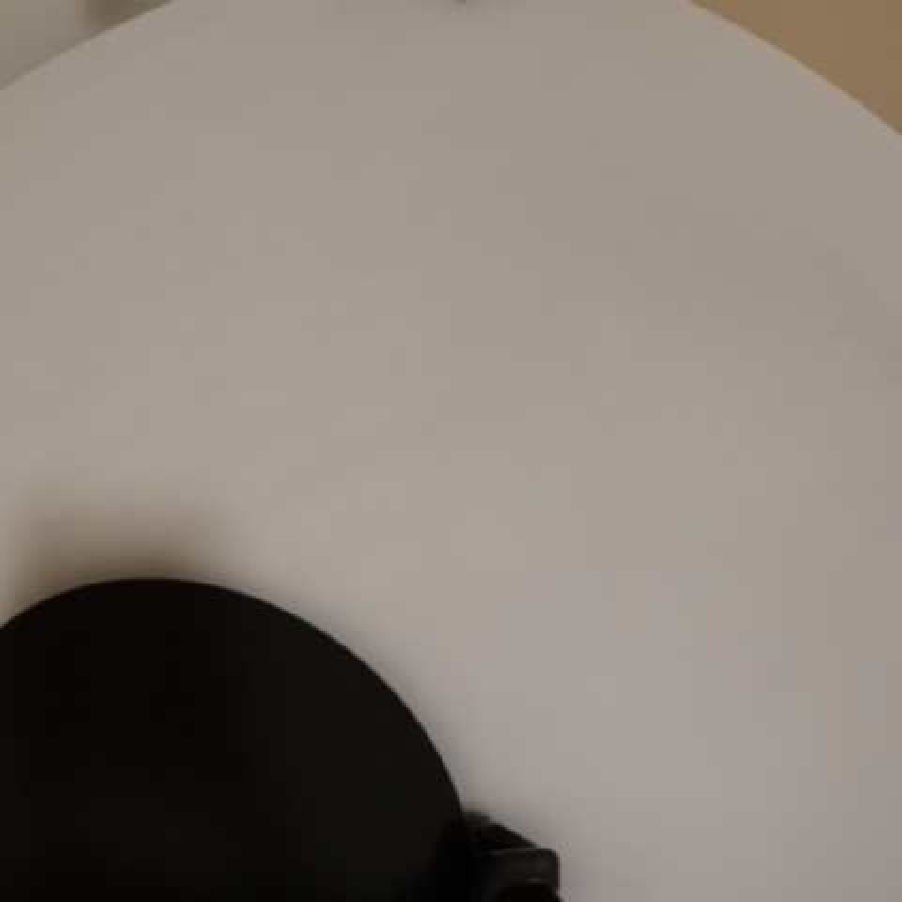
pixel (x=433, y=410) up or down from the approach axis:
up
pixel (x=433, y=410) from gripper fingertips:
93 millimeters
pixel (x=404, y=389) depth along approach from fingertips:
68 millimeters
